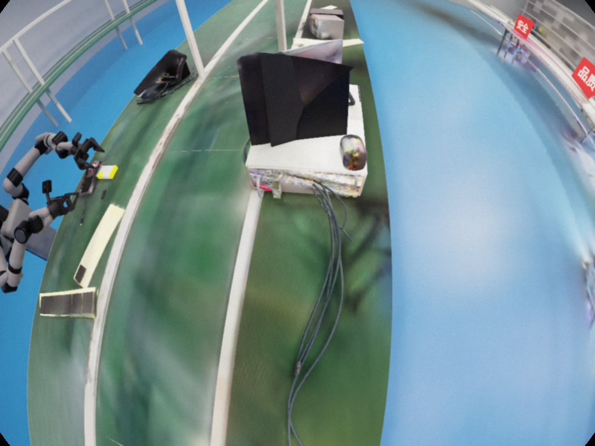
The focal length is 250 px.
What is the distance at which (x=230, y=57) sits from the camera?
1.186 meters

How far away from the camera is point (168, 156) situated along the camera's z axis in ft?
2.776

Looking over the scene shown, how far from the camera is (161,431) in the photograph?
439mm

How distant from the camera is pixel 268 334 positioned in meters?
0.561

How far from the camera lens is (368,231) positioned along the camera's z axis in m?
0.671

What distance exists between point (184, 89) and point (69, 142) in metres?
0.616

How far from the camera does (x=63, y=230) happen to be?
713 millimetres

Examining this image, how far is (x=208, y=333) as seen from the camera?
57.1cm

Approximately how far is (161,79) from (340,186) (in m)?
1.079

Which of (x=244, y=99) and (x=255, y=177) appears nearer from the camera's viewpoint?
(x=244, y=99)

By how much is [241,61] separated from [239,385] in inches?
29.76

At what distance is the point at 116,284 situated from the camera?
629 mm

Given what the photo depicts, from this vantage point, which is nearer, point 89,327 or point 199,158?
point 89,327

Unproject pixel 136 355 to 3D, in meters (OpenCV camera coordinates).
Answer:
(-0.452, 0.374, 0.535)

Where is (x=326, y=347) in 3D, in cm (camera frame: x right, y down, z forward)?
(6.8, 29.5, 54.2)

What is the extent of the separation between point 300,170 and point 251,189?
0.654ft

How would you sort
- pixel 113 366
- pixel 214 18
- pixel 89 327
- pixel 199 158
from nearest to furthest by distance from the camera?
1. pixel 113 366
2. pixel 89 327
3. pixel 199 158
4. pixel 214 18
